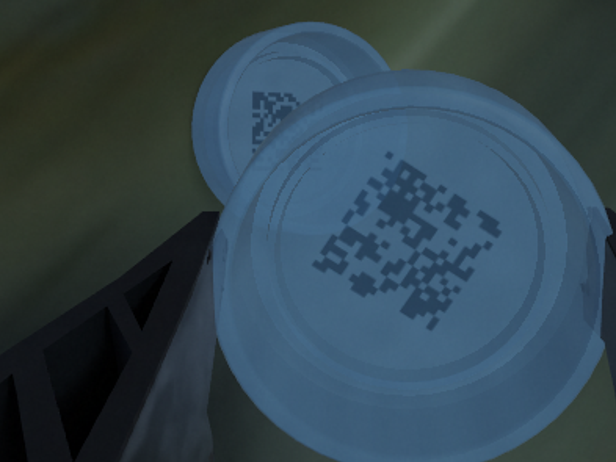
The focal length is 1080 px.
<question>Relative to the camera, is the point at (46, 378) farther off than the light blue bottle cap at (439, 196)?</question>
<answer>no</answer>
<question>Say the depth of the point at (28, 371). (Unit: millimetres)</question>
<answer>Roughly 68 millimeters from the viewpoint.</answer>
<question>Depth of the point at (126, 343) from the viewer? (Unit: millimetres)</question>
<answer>Maybe 71 millimeters.</answer>
